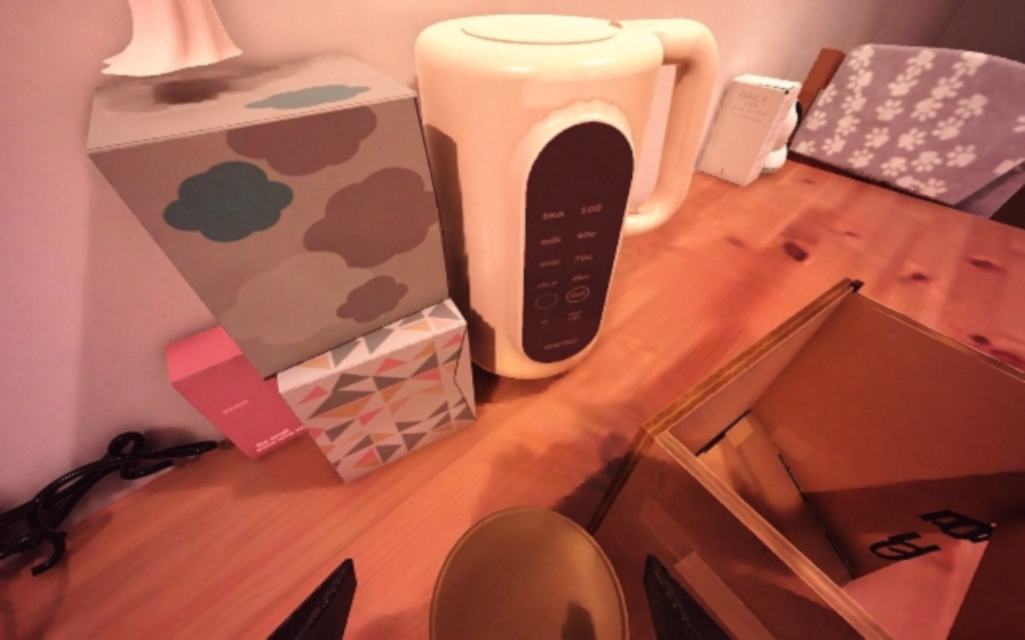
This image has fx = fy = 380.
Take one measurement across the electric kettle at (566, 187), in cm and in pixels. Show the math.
Actual size ≈ 24.5 cm
Edges: (566, 16), (566, 369)
Size in pixels = 369 − 16 = 353 px
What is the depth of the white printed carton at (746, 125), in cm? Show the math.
Actual size ≈ 9.9 cm
Edges: (717, 115), (777, 137)
Size in pixels = √((777 − 717)² + (137 − 115)²) = 64 px
Distance from the camera = focal length × actual size / size in pixels = 380 × 9.9 / 64 = 58.8 cm
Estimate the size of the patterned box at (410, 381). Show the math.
Actual size ≈ 11.1 cm
Edges: (306, 430), (470, 354)
Size in pixels = √((470 − 306)² + (430 − 354)²) = 181 px
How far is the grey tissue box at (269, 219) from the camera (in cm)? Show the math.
Actual size ≈ 15.4 cm
Edges: (241, 65), (297, 364)
Size in pixels = √((297 − 241)² + (364 − 65)²) = 304 px
Distance from the camera = focal length × actual size / size in pixels = 380 × 15.4 / 304 = 19.2 cm
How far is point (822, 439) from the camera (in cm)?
22.8
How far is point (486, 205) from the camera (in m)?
0.228
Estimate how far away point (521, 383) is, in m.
0.357
